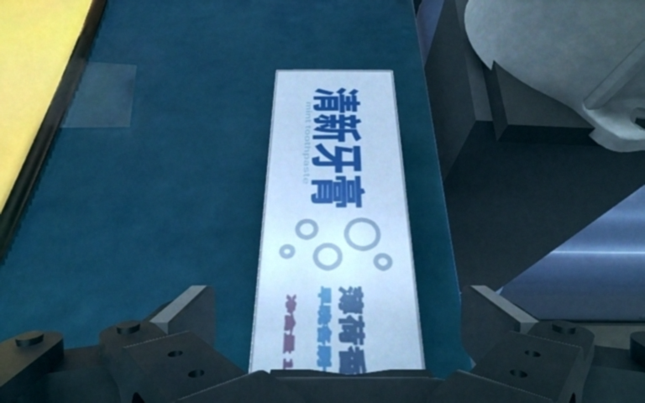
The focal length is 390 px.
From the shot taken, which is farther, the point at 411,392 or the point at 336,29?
the point at 336,29

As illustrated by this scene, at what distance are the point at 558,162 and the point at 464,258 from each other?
18.0cm

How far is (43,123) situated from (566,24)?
283 millimetres

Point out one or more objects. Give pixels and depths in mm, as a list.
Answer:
- white toothpaste box (317,286): 139 mm

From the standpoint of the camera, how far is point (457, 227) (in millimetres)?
358

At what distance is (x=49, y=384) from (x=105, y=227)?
0.414 feet

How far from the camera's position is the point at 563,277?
0.557m

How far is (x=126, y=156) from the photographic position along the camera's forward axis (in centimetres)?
21.5

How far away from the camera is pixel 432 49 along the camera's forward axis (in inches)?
13.69

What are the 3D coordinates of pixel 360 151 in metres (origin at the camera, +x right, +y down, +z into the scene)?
(0.016, -0.021, 0.167)

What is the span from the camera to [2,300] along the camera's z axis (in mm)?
177

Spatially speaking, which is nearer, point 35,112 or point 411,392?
point 411,392

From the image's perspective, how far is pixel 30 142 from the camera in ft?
0.707

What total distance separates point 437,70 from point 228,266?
0.241 m

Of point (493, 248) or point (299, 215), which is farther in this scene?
point (493, 248)

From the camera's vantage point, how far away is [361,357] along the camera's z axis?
0.127 metres

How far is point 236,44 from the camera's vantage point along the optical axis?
25.8 centimetres

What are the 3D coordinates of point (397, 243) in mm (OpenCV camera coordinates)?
(28, 16, 146)
